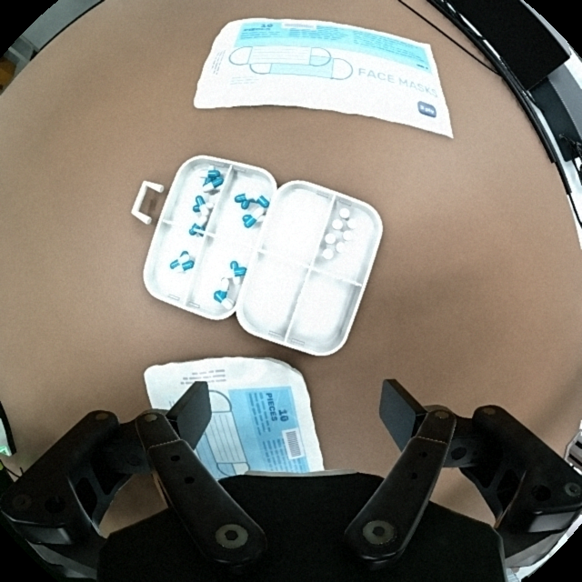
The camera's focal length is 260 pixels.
(1) Depth estimate for the spot at x=443, y=146, please. [m] Answer in JSON.
Solution: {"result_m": 0.184}
(2) If I'm looking through this camera, how far away is the spot at x=315, y=371? [m] Answer in JSON.
Solution: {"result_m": 0.195}
(3) How much distance lies between the open white pill box near x=235, y=236 and the flat white packet near x=308, y=81, point to point? [m] Answer in JSON.
Solution: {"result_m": 0.155}
(4) Is the gap between the camera and the open white pill box near x=235, y=236 smaller than 0.3 m? Answer in JSON.
Solution: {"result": true}
(5) What's the depth to the flat white packet near x=308, y=81? [m] Answer in JSON.
Solution: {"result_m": 0.172}
